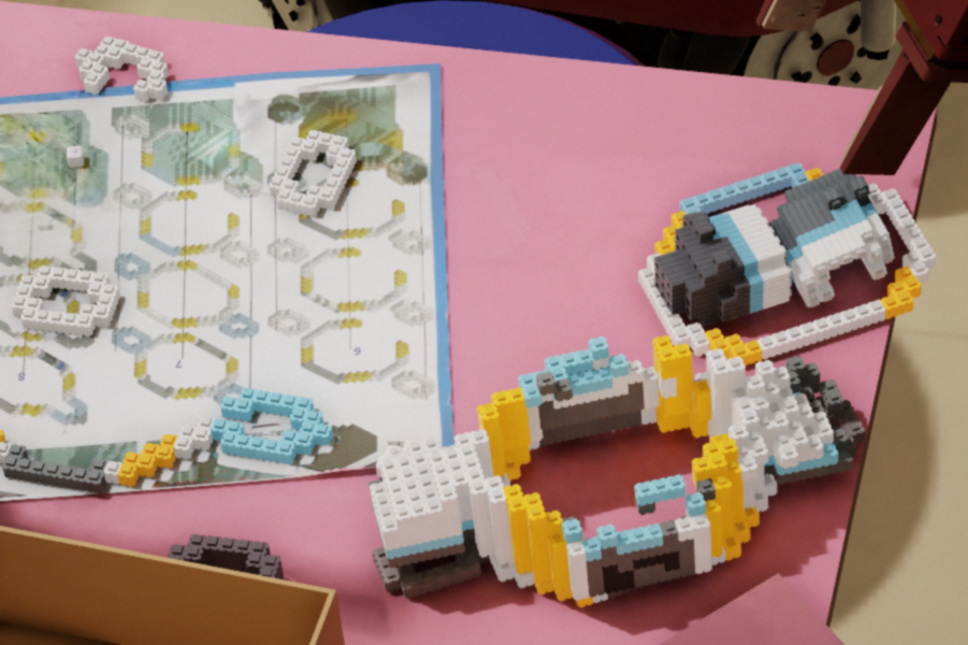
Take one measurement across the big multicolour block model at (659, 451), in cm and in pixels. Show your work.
Real span ~ 18.9 cm
Edge pixels: (379, 531), (846, 399)
Span in the image = sqrt((846 - 379)**2 + (531 - 399)**2) = 485 px
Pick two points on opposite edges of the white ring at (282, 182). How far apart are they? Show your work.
Real span ~ 2.9 cm
Edge pixels: (281, 158), (343, 188)
Span in the image = sqrt((343 - 281)**2 + (188 - 158)**2) = 69 px
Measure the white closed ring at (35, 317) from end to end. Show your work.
Real span ~ 4.1 cm
Edge pixels: (15, 295), (115, 306)
Span in the image = sqrt((115 - 15)**2 + (306 - 295)**2) = 101 px
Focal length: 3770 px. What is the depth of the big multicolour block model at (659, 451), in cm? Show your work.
Distance = focal length * real span / span in the image = 3770 * 18.9 / 485 = 146.9 cm
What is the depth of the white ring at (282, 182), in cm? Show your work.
Distance = focal length * real span / span in the image = 3770 * 2.9 / 69 = 158.4 cm
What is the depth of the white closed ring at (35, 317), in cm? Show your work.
Distance = focal length * real span / span in the image = 3770 * 4.1 / 101 = 153.0 cm
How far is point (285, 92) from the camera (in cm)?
157.7
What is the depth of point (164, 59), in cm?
159.7
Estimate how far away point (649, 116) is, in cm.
155.9
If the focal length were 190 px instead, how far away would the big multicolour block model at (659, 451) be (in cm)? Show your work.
Distance = focal length * real span / span in the image = 190 * 18.9 / 485 = 7.4 cm
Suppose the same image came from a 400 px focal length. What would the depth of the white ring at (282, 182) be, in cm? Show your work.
Distance = focal length * real span / span in the image = 400 * 2.9 / 69 = 16.8 cm
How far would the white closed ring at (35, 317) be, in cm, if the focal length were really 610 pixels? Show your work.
Distance = focal length * real span / span in the image = 610 * 4.1 / 101 = 24.8 cm
